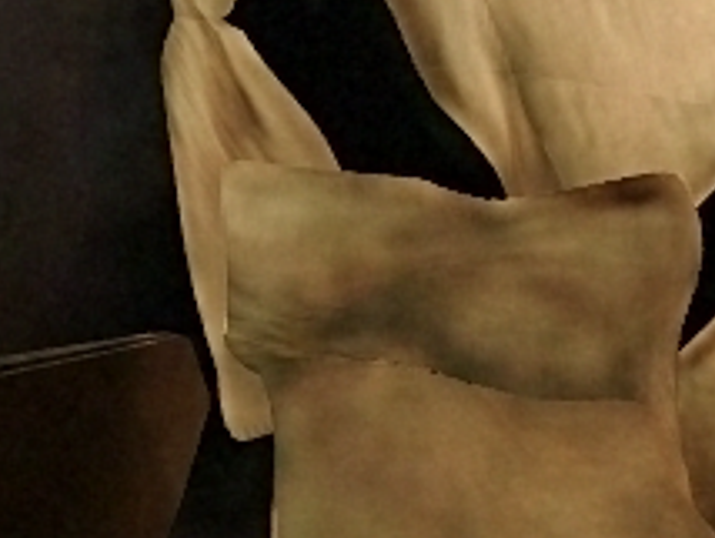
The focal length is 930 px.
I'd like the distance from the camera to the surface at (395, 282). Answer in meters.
0.102 meters
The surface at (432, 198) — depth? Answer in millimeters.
92 millimeters
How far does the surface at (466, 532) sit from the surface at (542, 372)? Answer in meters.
0.023 meters
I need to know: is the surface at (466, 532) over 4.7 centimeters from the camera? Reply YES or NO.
YES
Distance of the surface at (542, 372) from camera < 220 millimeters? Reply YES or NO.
YES
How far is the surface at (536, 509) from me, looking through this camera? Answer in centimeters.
9.7 centimeters
